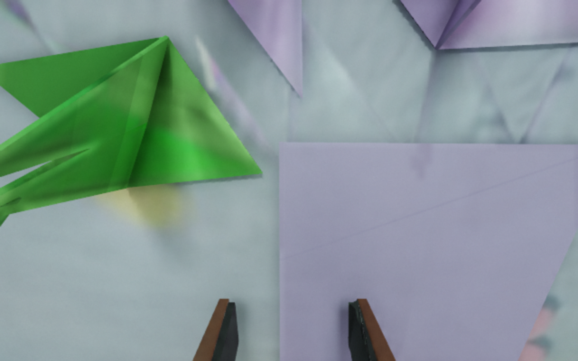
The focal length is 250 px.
Quick one: lateral offset from the jaws to the spot at (157, 153)? No need to be exact.
left: 6 cm
In the wrist cam view, is the spot at (443, 245) up or down from where the gripper points, and by how much? No need to be exact.
up: 3 cm
left/right + up/down from the gripper's centerline to the spot at (396, 13)
No need to be exact.
right: 4 cm / up: 13 cm
Would you say the spot at (443, 245) is left or right of the gripper?
right
How far must the end effector move forward until its tips are level with the spot at (443, 245)? No need to be exact.
2 cm
Along the tool's pointing axis, how far past the tip is the spot at (157, 153)? No need to be exact.
2 cm
